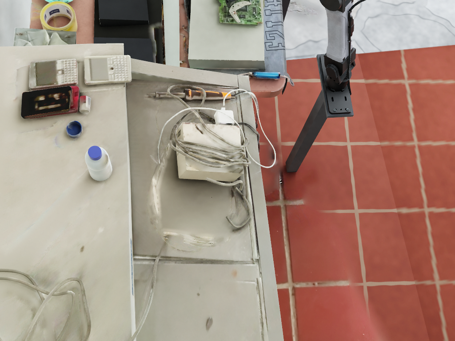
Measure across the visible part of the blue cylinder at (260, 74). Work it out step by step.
Real size: about 9.4 cm
Edges: (248, 74), (279, 75)
Apparent size = sqrt((279 - 248)^2 + (75 - 74)^2) = 31 px
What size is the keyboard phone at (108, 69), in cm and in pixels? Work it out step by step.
Real size: about 11.0 cm
Edges: (84, 70), (131, 69)
Apparent size = sqrt((131 - 84)^2 + (70 - 69)^2) = 47 px
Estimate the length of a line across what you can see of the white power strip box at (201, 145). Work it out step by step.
Real size: about 19.0 cm
Edges: (169, 139), (245, 154)
Apparent size = sqrt((245 - 169)^2 + (154 - 139)^2) = 77 px
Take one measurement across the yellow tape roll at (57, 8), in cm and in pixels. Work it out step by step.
Real size: about 10.3 cm
Edges: (40, 14), (75, 17)
Apparent size = sqrt((75 - 40)^2 + (17 - 14)^2) = 35 px
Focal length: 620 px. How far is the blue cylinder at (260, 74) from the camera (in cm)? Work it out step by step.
Distance from the camera = focal length * real size / apparent size = 620 * 9.4 / 31 = 188.0 cm
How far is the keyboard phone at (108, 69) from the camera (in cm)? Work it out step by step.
Distance from the camera = focal length * real size / apparent size = 620 * 11.0 / 47 = 145.1 cm
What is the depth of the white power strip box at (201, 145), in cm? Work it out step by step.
Distance from the camera = focal length * real size / apparent size = 620 * 19.0 / 77 = 153.0 cm
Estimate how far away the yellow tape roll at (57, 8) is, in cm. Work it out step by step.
Distance from the camera = focal length * real size / apparent size = 620 * 10.3 / 35 = 182.5 cm
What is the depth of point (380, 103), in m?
2.676
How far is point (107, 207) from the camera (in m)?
1.402
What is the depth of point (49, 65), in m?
1.482
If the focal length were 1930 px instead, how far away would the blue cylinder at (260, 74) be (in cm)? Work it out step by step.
Distance from the camera = focal length * real size / apparent size = 1930 * 9.4 / 31 = 585.2 cm
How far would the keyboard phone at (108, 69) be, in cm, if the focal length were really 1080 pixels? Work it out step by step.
Distance from the camera = focal length * real size / apparent size = 1080 * 11.0 / 47 = 252.8 cm
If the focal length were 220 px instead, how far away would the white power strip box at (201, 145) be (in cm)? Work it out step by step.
Distance from the camera = focal length * real size / apparent size = 220 * 19.0 / 77 = 54.3 cm
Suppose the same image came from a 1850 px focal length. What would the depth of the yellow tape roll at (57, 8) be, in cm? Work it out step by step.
Distance from the camera = focal length * real size / apparent size = 1850 * 10.3 / 35 = 544.4 cm
